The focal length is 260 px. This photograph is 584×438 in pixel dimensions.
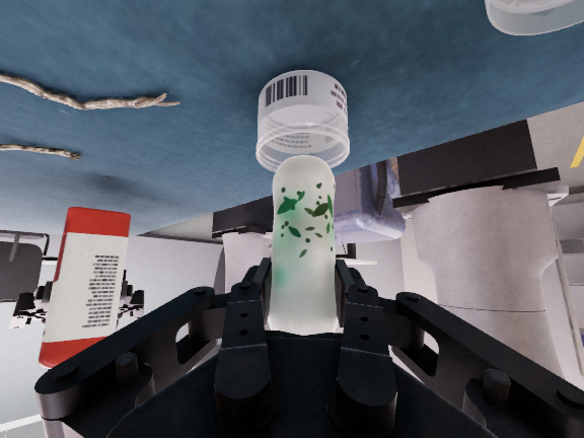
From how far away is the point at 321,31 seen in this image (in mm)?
118

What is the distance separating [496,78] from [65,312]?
0.38m

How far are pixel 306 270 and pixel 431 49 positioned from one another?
12.6cm

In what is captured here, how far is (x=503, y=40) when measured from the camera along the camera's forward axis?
12.4 centimetres

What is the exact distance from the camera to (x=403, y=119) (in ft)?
0.61

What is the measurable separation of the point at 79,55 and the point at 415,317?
198mm

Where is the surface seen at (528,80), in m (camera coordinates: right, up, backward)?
(0.135, 0.079, -0.150)

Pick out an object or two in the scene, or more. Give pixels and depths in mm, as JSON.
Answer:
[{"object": "round plastic container", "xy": [293, 124], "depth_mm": 130}, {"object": "small white bottle", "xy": [307, 302], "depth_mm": 124}]

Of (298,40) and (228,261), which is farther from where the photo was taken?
(228,261)

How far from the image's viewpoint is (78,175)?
0.29m

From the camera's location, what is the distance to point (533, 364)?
70 mm

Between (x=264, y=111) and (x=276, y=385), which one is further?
(x=264, y=111)

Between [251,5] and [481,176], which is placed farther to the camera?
[481,176]

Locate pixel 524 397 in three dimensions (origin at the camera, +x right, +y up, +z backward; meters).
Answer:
(0.055, -0.043, -0.063)

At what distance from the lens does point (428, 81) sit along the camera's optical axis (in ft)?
0.49

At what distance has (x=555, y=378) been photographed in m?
0.07

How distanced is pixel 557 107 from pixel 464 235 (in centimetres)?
17.4

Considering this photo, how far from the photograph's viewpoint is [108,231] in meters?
0.27
